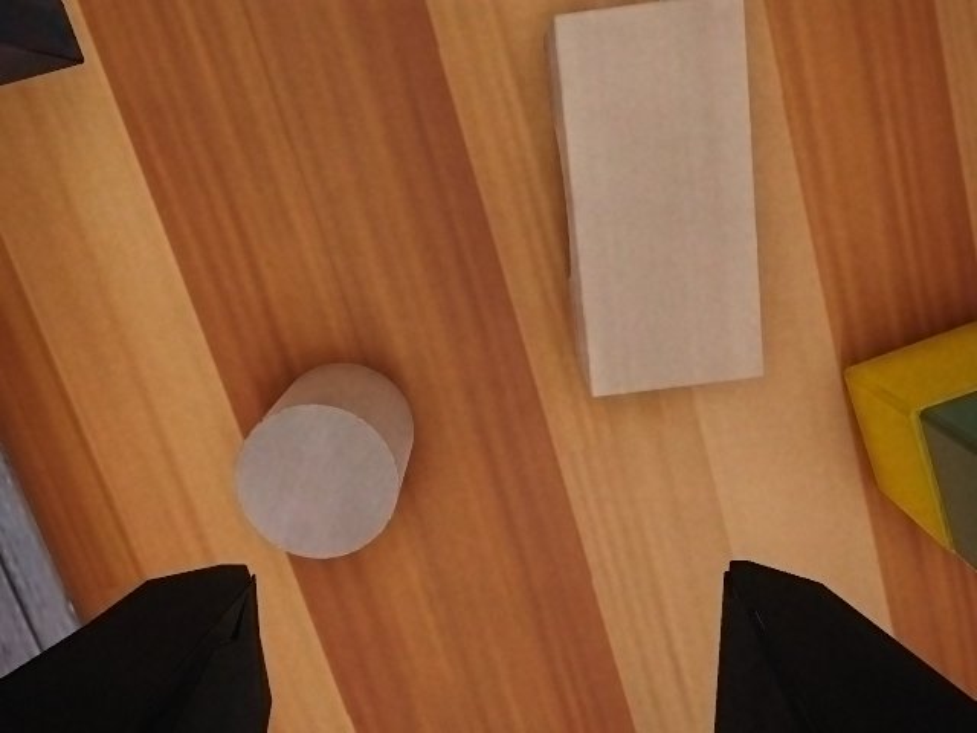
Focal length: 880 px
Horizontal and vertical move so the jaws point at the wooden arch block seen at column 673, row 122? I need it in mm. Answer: Right 29 mm; up 60 mm.
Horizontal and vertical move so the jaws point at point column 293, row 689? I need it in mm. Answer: Left 42 mm; down 59 mm.
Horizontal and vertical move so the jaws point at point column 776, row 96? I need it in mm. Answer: Right 54 mm; up 66 mm.
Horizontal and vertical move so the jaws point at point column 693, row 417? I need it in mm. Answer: Right 42 mm; up 3 mm.
